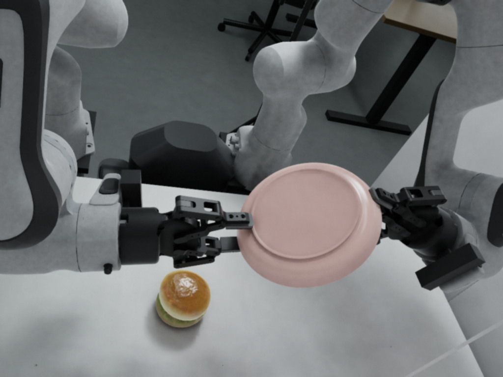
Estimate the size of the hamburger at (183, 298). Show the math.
Physical span: about 9.0 cm
Edge pixels: (174, 326), (192, 272)
Apparent span = sqrt((192 - 174)^2 + (326 - 272)^2) = 57 px
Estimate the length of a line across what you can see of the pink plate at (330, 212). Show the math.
Physical span: about 18.7 cm
Edge pixels: (245, 259), (369, 192)
Apparent span = sqrt((369 - 245)^2 + (259 - 192)^2) = 141 px
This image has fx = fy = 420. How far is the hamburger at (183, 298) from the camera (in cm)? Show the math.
Depth = focal length * physical span / apparent span = 420 * 9.0 / 57 = 66.3 cm
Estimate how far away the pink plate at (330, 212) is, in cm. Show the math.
Depth = focal length * physical span / apparent span = 420 * 18.7 / 141 = 55.7 cm
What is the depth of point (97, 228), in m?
0.506
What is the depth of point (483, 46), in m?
0.595
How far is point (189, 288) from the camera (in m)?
0.677
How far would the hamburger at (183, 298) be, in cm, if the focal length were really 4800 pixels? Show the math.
Depth = focal length * physical span / apparent span = 4800 * 9.0 / 57 = 757.9 cm
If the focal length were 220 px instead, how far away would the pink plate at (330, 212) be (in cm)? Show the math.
Depth = focal length * physical span / apparent span = 220 * 18.7 / 141 = 29.2 cm
